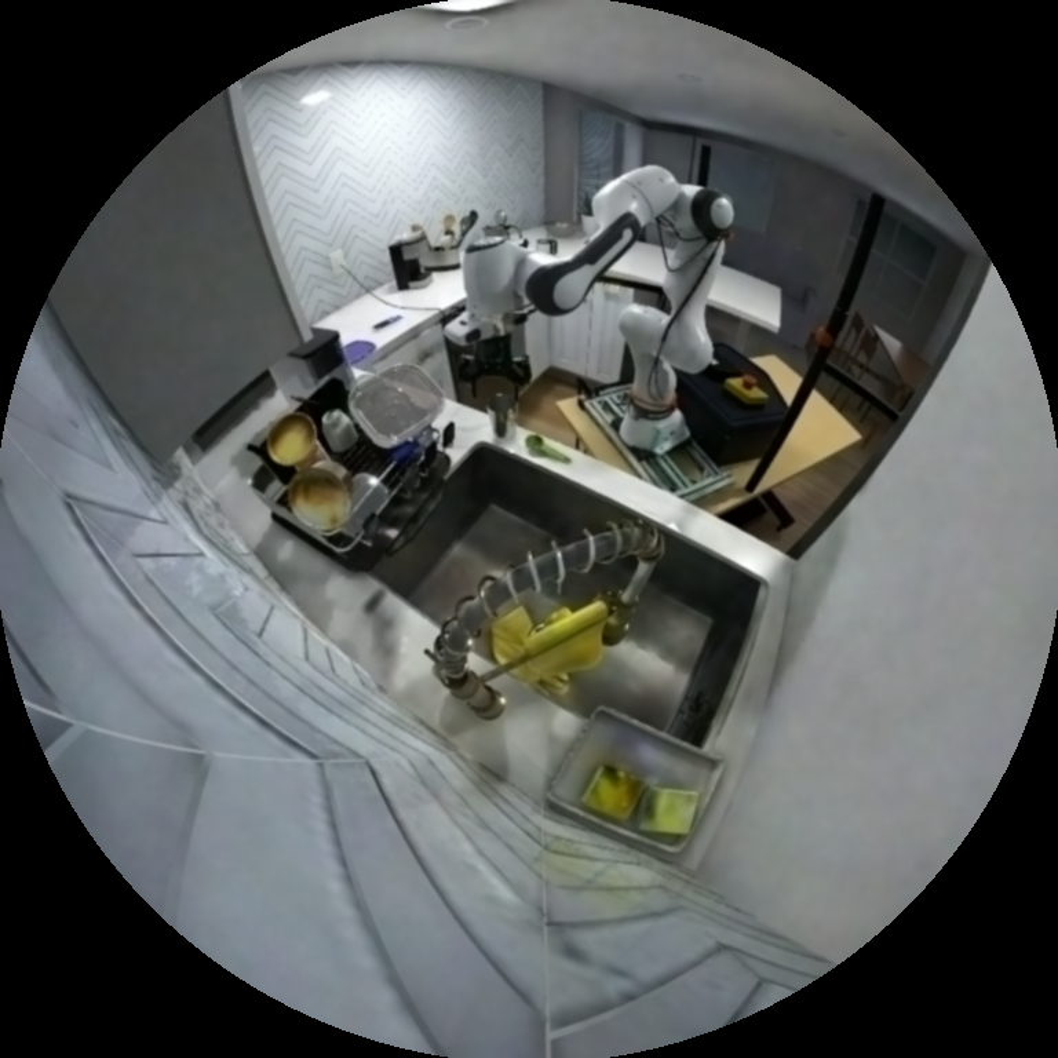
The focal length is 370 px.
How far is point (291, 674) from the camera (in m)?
0.25
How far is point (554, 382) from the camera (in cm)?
250.4
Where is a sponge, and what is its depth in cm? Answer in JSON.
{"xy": [679, 805], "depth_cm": 40.4}
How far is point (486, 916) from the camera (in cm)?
9.4
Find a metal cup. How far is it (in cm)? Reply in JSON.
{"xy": [500, 419], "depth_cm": 77.2}
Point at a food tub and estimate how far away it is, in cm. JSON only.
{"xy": [390, 415], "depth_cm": 62.3}
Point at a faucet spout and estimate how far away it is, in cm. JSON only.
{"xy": [648, 555], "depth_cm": 27.9}
